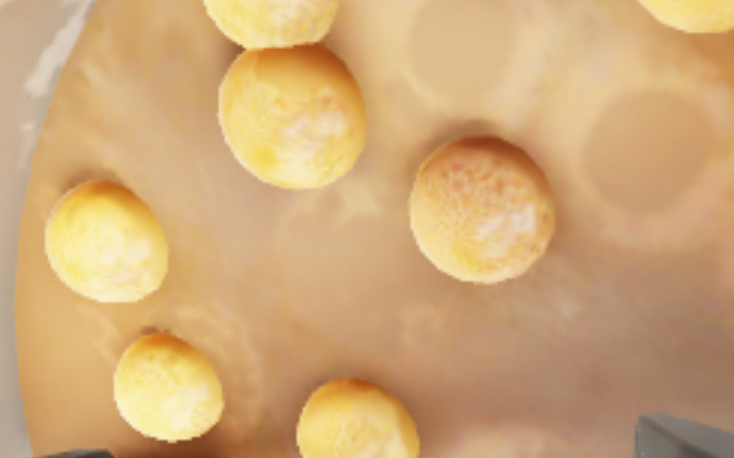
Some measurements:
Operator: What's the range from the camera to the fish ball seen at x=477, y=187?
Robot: 148 millimeters
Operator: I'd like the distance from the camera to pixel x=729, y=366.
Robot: 147 millimeters
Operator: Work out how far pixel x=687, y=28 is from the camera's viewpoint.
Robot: 131 millimeters
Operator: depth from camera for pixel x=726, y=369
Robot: 148 millimeters
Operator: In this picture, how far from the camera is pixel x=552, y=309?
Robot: 160 millimeters
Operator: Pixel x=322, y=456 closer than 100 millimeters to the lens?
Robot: no
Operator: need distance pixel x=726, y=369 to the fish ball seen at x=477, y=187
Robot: 54 millimeters
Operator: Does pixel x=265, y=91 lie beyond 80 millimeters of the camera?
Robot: yes
